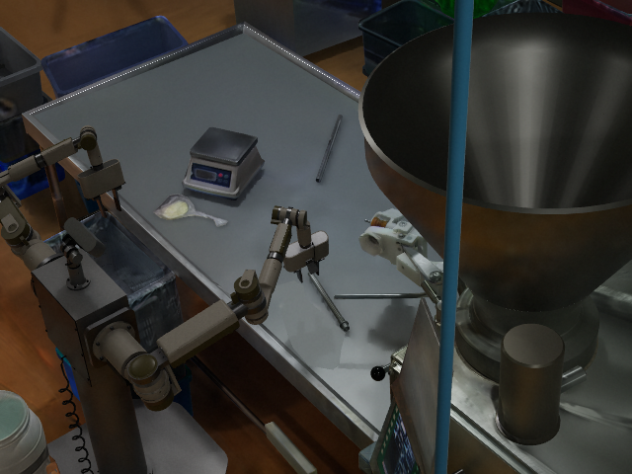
the grey yellow utensil at 166,210 distance from lens: 4.03 meters
3D dist the flat polygonal sheet at 311,324 to the digital scale at 219,153: 0.83 meters
camera-to-white hinged assembly at 405,270 distance: 3.36 meters
depth order the thin metal tube at 339,118 vs the metal shaft at 343,324 - farther: the thin metal tube
